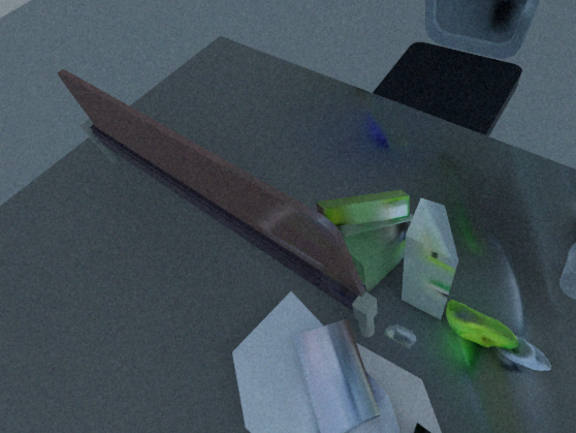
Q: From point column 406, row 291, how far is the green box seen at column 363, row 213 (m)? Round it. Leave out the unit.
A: 0.2
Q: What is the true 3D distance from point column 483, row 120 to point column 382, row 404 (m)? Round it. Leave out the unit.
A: 1.2
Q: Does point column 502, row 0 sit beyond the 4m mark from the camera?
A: no
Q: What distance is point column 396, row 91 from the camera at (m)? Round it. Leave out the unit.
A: 1.6
